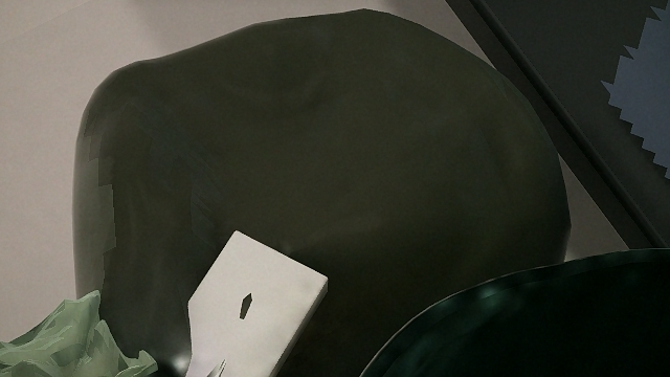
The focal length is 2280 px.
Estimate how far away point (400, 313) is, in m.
0.86
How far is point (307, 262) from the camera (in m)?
0.83
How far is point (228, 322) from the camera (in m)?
0.81
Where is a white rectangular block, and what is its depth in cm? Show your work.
Position in the image: (265, 324)
Edge pixels: (195, 290), (292, 348)
Size in the image = √((292 - 195)² + (348 - 290)²) = 113 px
Physical size ≈ 4.0 cm
Depth = focal length × physical size / size in the image = 2280 × 4.0 / 113 = 80.7 cm
